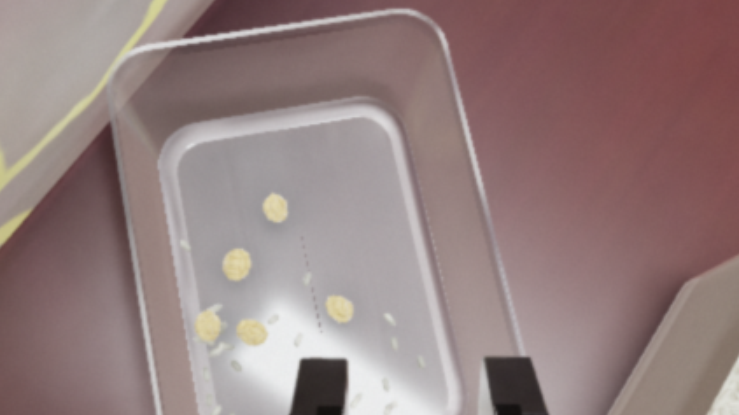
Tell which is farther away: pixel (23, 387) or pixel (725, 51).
Seen from the camera, of pixel (23, 387) and pixel (725, 51) the further one is pixel (725, 51).
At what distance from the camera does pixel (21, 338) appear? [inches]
The distance between the lens and pixel (21, 338) is 12.3 inches.
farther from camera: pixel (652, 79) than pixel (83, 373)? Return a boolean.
true
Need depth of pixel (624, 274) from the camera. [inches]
The distance between the lens and pixel (624, 274) is 13.3 inches.
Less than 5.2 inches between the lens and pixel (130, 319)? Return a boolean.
false
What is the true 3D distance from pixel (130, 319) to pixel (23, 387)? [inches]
A string stretched from pixel (130, 319) to pixel (23, 387) would measure 1.6 inches.
